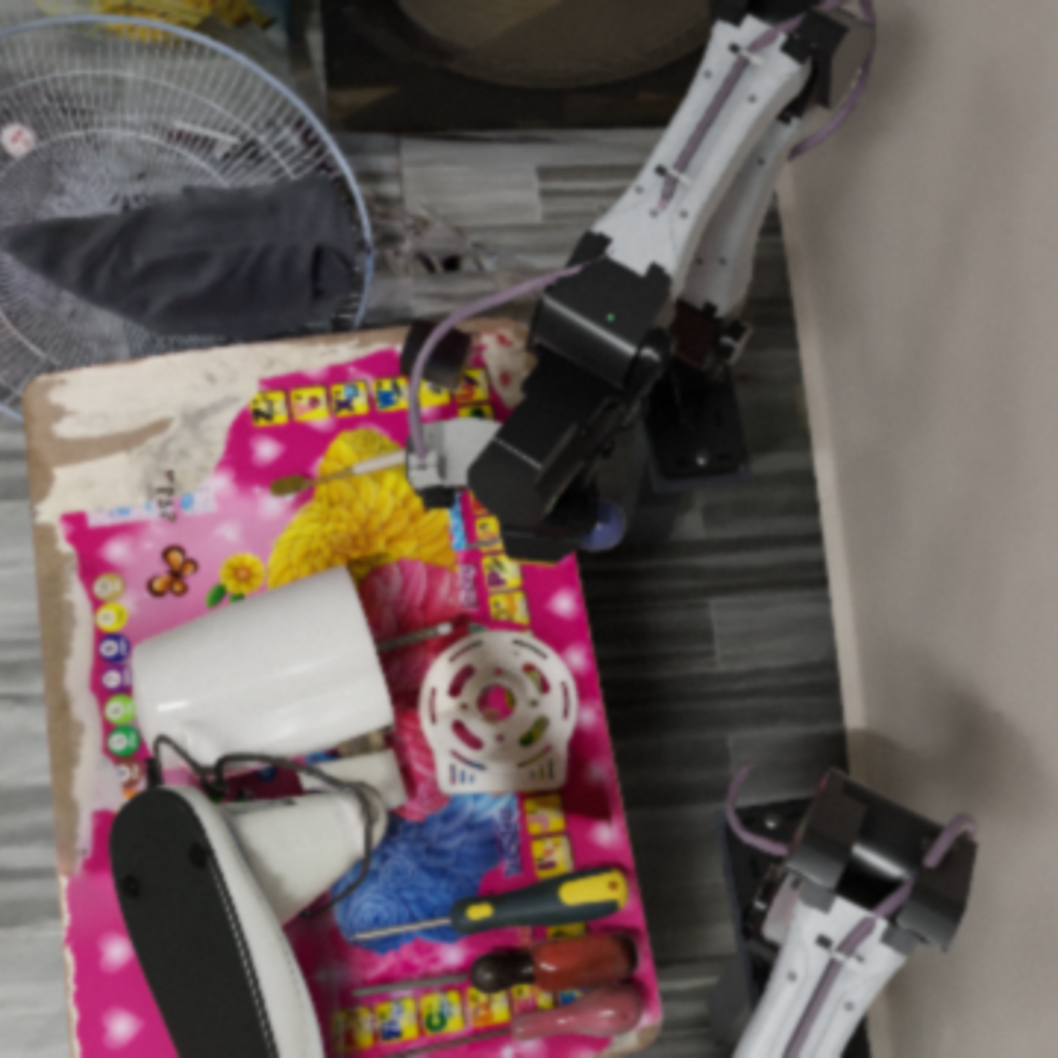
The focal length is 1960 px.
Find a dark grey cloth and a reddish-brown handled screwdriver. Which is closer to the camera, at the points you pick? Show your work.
Dark grey cloth: pixel (130, 263), depth ≈ 181.8 cm
Reddish-brown handled screwdriver: pixel (498, 974), depth ≈ 137.3 cm
Depths: 137.3 < 181.8
Closer: reddish-brown handled screwdriver
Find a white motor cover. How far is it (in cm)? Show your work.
Pixel: (512, 671)
Edge pixels: (499, 628), (499, 792)
Apparent size = 792 − 628 = 164 px
Physical size ≈ 12.7 cm
Depth = focal length × physical size ÷ apparent size = 1960 × 12.7 ÷ 164 = 151.8 cm
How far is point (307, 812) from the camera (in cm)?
134.1
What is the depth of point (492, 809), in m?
1.452
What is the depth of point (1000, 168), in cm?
138.2
